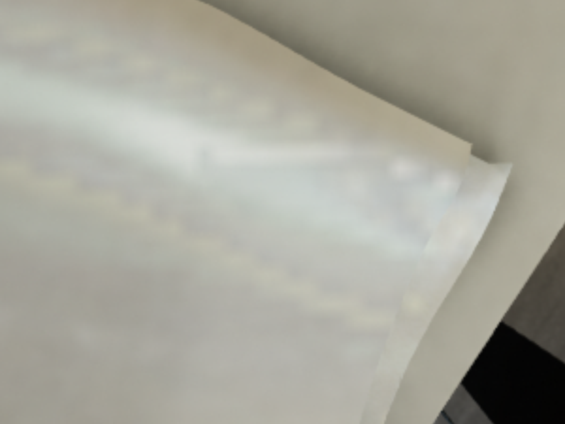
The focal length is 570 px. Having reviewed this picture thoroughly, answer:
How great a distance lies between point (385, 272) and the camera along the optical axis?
0.160 metres

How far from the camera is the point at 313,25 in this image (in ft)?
0.542

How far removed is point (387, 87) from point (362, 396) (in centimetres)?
9.1

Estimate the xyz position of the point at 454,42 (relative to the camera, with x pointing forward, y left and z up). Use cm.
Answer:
(16.3, -5.0, 4.8)

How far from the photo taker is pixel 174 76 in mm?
155

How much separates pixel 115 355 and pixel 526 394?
0.461 meters

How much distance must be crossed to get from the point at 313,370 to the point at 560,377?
0.403 meters

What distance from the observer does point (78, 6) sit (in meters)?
0.157

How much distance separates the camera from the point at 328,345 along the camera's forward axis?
165 mm

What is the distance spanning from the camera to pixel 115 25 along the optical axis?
0.512 ft

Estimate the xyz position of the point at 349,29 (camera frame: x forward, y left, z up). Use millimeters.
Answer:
(165, -20, 51)

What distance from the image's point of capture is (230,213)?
163mm

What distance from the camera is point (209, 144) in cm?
15.8

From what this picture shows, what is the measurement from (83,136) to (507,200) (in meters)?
0.122

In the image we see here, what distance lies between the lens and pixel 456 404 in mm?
1025

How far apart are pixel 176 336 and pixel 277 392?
34mm

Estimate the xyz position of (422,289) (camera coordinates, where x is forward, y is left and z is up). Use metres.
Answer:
(0.162, -0.041, -0.023)
